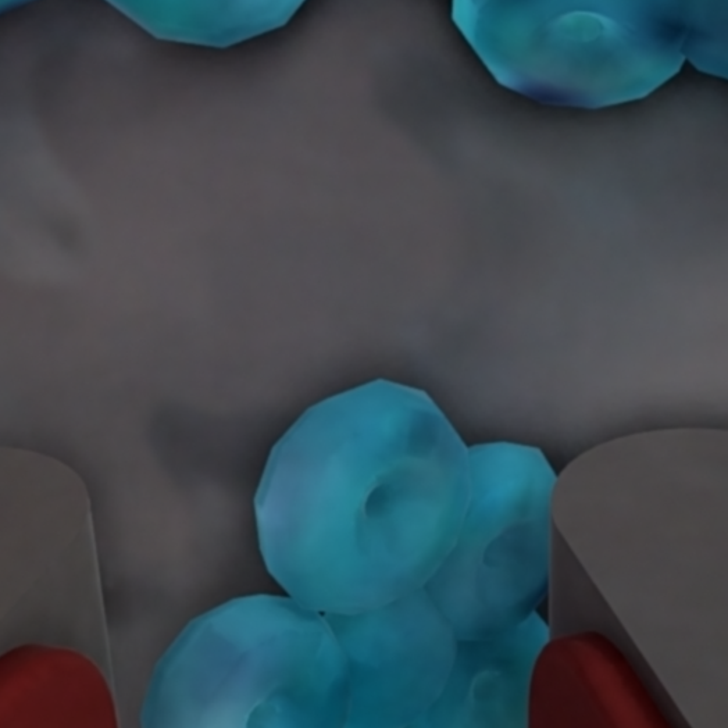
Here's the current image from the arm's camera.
Q1. Check whether the distance from the camera to the point at <653, 653> exceeds 150 mm. Yes or no?
A1. no

Q2. Depth reading at the point at <300, 267>?
A2. 96 mm

Q3. how about the point at <586, 354>, is it farther than 53 mm from the camera
Yes or no?
A3. yes

Q4. Camera-to-point at <203, 652> range?
A4. 77 mm

Q5. How far does the point at <102, 712> lie from the point of view of this shot?
A5. 73 mm

Q6. what depth is the point at <293, 170> at
A6. 94 mm

Q7. What's the depth of the point at <275, 450> in this frame?
A7. 79 mm

